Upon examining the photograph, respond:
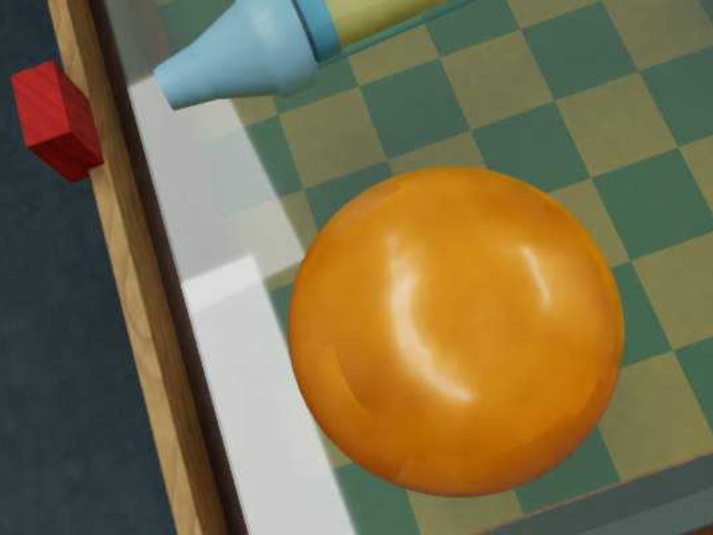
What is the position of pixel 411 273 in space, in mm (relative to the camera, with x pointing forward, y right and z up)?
(143, 11, -1)

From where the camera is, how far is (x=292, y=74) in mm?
202

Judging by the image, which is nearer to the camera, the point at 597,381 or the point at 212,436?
the point at 597,381

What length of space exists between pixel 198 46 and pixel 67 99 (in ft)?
0.130

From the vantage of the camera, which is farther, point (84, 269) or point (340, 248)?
point (84, 269)

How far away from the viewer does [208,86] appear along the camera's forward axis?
0.672 ft

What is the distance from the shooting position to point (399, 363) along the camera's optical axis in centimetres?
14.1

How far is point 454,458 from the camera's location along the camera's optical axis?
0.470ft

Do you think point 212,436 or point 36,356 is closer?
point 212,436

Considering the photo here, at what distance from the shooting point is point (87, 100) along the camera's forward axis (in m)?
0.204

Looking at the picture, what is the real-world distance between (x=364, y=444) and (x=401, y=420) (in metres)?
0.012

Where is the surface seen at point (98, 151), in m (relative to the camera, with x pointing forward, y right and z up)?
(0.197, -0.071, 0.032)

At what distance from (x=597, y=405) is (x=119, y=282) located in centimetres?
12.1

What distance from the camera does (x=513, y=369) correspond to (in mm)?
139

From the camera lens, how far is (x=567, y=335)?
142 mm

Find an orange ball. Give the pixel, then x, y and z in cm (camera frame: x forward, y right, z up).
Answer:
(426, 349), at (14.0, 1.3, -1.6)

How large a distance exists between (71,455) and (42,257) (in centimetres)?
9.2

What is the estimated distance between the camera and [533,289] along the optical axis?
142 millimetres
